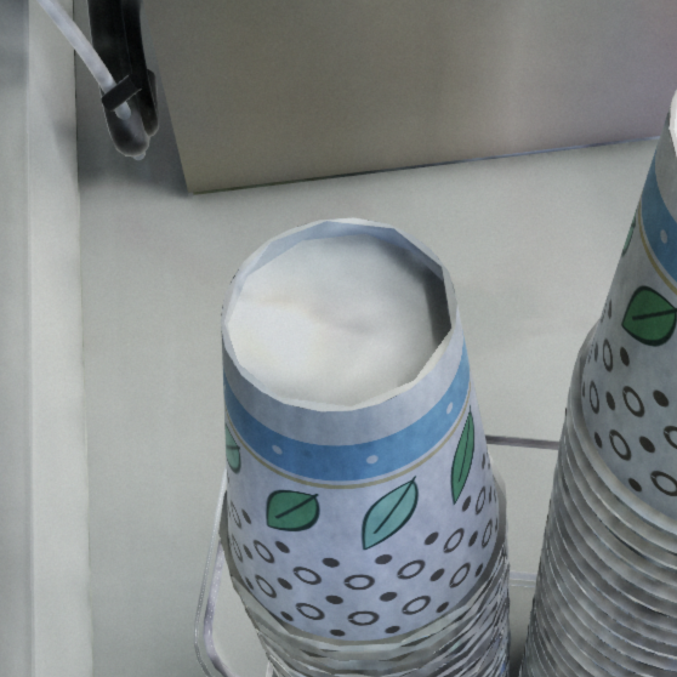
- how far away is the spot at <166, 676> from the camera in this shot
- Around 64.2 centimetres
- What depth does the camera see the spot at <450, 419> at?
- Around 41.0 centimetres
- Could you estimate how far the spot at <456, 549> is from the camera?
- Around 45.2 centimetres
- From the camera's viewpoint, is the spot at <388, 191> closer in than the spot at <282, 608>? True or false?
- False
- Please report the distance between the lens and the spot at <92, 124>.
- Around 81.0 centimetres
- Please report the distance between the lens and the spot at <610, 483>.
- Around 42.0 centimetres
